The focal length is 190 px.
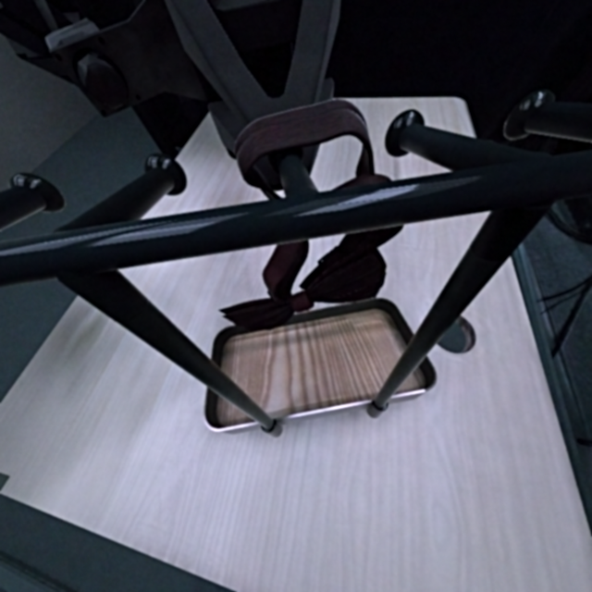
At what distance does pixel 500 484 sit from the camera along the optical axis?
0.551ft

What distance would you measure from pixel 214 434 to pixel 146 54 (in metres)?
0.291

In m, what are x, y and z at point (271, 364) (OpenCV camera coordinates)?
(-0.026, 0.073, 0.204)

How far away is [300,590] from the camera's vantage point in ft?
0.501

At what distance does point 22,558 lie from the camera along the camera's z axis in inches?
26.13

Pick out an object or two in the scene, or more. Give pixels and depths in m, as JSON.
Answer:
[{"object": "dark red bow tie", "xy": [342, 266], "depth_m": 0.113}, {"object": "black hook rack", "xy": [339, 351], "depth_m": 0.204}]

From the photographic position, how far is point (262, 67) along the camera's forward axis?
110 mm

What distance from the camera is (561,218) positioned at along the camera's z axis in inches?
41.09

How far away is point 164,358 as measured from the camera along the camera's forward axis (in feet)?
0.785

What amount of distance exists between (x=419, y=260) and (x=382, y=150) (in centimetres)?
25.5

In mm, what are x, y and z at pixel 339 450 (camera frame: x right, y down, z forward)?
(42, 150, 187)

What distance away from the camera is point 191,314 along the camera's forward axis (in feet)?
0.856

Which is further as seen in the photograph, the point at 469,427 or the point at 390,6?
the point at 390,6

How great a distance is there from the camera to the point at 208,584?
0.602 meters

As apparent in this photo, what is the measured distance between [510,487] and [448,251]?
0.251m

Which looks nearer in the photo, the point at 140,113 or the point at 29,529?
the point at 29,529

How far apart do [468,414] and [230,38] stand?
316mm

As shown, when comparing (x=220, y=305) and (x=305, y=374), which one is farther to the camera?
(x=220, y=305)
